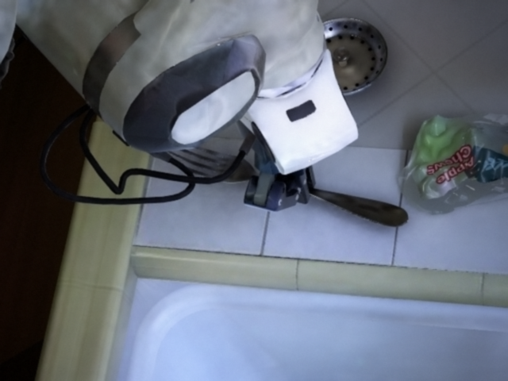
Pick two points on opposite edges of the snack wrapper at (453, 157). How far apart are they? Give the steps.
Actual size ≈ 7.9 cm
Endpoints: (453, 118), (453, 210)
Size in the image = 210 − 118 = 92 px
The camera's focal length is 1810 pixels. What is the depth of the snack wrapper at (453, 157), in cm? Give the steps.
Distance = focal length × actual size / size in the image = 1810 × 7.9 / 92 = 155.4 cm
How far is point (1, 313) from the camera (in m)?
2.55
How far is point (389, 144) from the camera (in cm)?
152.7
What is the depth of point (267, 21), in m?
1.20
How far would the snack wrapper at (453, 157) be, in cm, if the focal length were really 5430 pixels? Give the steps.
Distance = focal length × actual size / size in the image = 5430 × 7.9 / 92 = 466.3 cm
